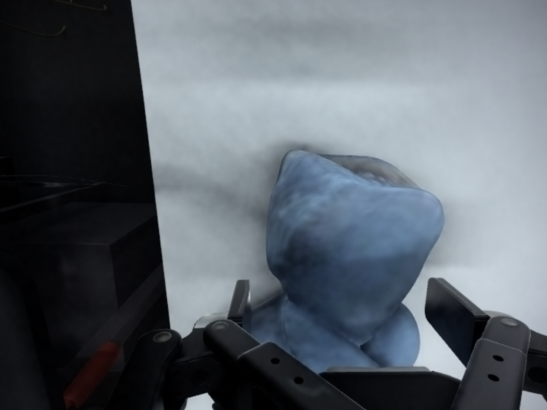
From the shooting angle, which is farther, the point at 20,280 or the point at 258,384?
the point at 20,280

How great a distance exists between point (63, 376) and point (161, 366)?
1.272 ft

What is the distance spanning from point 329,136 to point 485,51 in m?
0.082

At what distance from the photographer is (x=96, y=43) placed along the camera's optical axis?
1079 millimetres

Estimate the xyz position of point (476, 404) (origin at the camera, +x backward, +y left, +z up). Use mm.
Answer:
(-71, -46, -45)

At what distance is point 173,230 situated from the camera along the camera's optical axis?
18.1cm

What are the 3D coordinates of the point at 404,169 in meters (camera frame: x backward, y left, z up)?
(-0.171, -0.069, 0.018)

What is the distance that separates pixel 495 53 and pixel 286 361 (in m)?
0.170

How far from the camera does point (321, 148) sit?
0.170 metres

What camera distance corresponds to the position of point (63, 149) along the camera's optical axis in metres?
1.156

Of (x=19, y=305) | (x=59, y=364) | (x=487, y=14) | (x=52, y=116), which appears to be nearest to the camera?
(x=487, y=14)

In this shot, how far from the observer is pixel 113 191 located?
1.184 meters

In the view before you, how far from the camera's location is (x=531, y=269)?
181 mm

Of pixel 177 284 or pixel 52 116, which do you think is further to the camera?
pixel 52 116

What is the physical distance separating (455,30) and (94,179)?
4.121 feet

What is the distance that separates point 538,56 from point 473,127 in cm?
4.1

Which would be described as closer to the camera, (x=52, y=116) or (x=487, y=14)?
(x=487, y=14)

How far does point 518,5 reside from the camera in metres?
0.154

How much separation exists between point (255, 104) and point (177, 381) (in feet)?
0.417

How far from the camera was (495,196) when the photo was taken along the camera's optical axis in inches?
6.80

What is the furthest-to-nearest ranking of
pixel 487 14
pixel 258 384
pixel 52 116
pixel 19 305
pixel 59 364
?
pixel 52 116 → pixel 59 364 → pixel 19 305 → pixel 487 14 → pixel 258 384

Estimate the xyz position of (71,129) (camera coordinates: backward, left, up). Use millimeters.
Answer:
(-1140, 704, 260)

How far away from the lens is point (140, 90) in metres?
1.106
